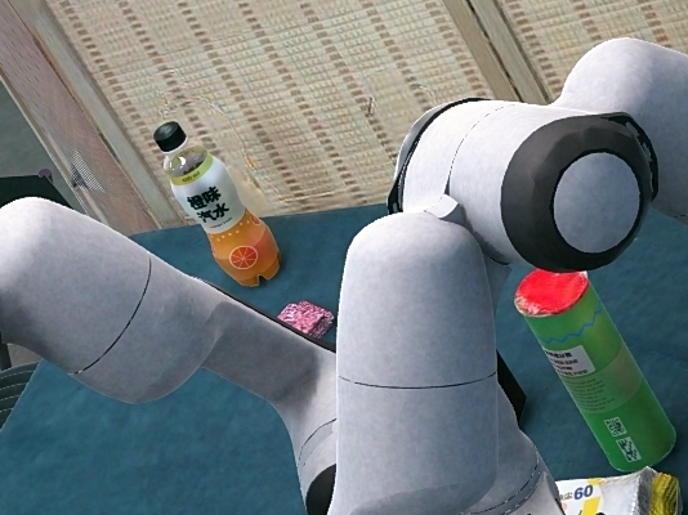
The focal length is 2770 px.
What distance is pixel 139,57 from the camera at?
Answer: 3.07 meters.
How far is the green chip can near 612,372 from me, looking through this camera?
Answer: Somewhere near 2.43 meters.
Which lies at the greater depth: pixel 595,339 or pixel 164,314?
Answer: It would be pixel 595,339.
